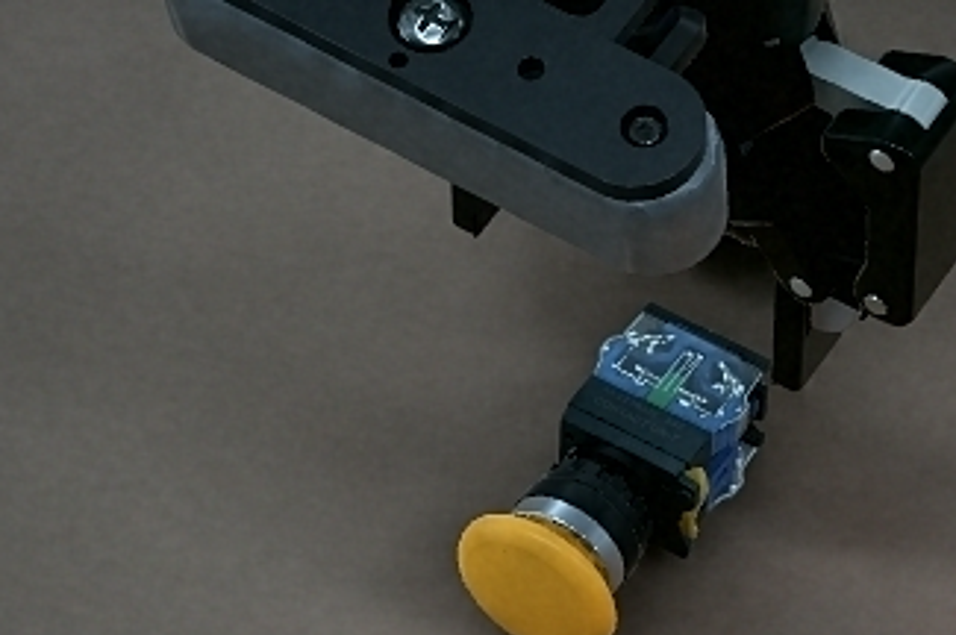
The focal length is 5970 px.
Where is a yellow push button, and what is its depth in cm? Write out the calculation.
Position in the image: (589, 536)
Edges: (510, 634), (728, 338)
Size in pixels = √((728 − 510)² + (634 − 338)²) = 368 px
Real size ≈ 8.5 cm
Depth = focal length × real size ÷ size in pixels = 5970 × 8.5 ÷ 368 = 137.9 cm
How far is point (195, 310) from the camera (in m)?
1.389
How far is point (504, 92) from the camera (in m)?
1.118
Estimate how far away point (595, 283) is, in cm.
140.2
